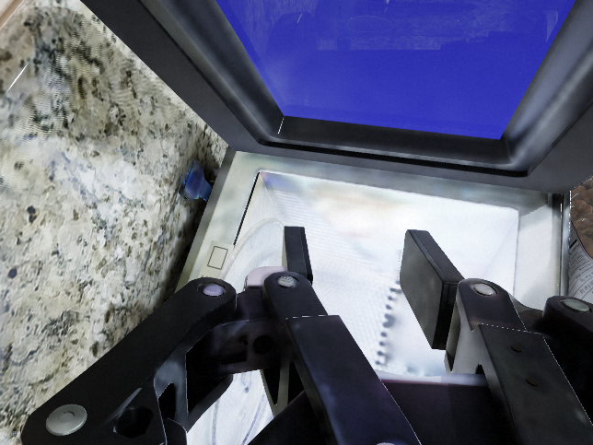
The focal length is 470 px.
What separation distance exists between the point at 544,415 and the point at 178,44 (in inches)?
8.51

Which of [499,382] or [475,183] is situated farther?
[475,183]

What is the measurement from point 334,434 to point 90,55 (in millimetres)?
258

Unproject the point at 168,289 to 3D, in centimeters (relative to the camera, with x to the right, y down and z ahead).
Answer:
(-11.6, 5.8, 41.3)

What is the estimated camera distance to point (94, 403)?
0.255 ft

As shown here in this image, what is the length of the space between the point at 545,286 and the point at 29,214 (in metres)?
0.33

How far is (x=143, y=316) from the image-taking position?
37.9cm

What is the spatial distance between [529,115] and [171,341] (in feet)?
0.79

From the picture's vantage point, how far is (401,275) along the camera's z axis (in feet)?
0.56

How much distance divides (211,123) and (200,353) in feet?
0.86

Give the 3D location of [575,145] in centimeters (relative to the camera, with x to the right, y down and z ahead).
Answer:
(14.4, -4.3, 26.8)

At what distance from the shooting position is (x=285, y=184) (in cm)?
43.7

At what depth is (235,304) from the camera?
0.11 metres

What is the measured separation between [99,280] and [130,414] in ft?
0.84

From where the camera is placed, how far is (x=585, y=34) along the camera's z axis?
18.4 centimetres

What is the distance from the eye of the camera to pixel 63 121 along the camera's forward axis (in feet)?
0.81

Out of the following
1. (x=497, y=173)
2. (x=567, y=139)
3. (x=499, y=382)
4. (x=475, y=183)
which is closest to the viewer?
(x=499, y=382)

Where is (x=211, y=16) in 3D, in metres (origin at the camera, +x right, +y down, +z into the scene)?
(-0.043, -0.104, 0.224)

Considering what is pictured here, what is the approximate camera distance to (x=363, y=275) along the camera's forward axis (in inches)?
24.69

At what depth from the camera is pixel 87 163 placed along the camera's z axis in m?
0.27

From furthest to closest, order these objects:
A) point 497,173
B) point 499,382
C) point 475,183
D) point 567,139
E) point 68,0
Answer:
point 475,183
point 497,173
point 567,139
point 68,0
point 499,382

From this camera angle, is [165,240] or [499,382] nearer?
[499,382]
